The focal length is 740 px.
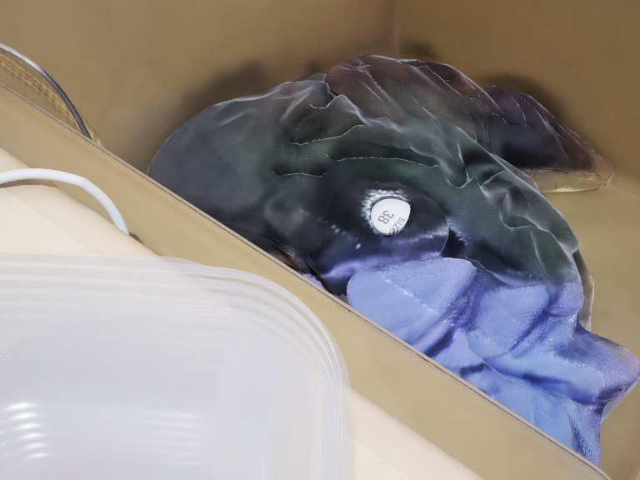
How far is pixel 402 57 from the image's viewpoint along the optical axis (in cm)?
107.7

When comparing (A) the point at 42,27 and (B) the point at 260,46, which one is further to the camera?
(B) the point at 260,46

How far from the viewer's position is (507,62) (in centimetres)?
96.8

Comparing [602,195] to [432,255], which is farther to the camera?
[602,195]

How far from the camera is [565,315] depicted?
1.870 ft

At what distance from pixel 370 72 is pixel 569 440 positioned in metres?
0.461

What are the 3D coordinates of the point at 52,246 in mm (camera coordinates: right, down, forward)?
(-126, 3, 347)

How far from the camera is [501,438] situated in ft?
1.217

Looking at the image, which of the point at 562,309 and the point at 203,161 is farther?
the point at 203,161

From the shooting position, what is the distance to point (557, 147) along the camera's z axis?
0.903 meters

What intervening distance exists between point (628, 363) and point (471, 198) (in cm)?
19.0

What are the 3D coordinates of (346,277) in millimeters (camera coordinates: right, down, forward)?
(22, 31, 610)

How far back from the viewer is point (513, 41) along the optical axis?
945 millimetres

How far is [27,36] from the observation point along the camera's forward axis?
0.615 meters

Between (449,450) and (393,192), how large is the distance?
12.12 inches

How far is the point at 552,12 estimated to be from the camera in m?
0.890

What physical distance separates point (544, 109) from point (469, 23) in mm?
152
